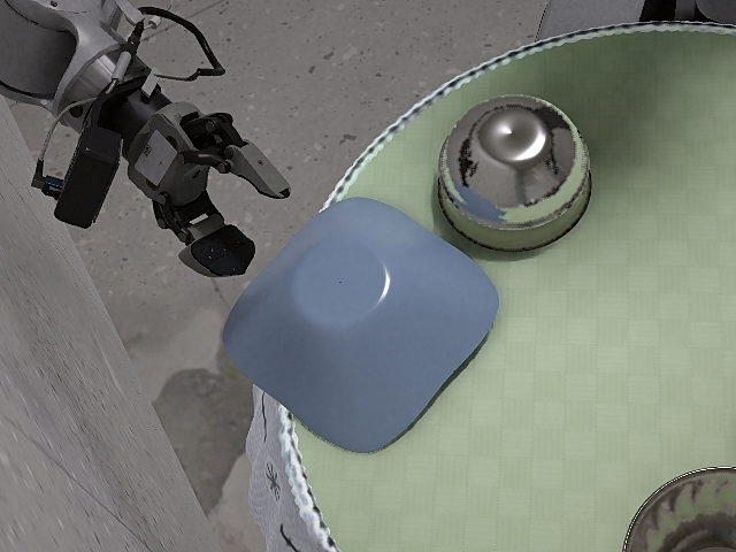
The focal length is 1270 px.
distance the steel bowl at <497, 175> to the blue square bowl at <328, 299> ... 16.3 centimeters
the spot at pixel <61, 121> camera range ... 98.1 centimeters
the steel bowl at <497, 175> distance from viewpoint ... 97.9 centimeters
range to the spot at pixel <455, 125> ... 102.0 centimeters
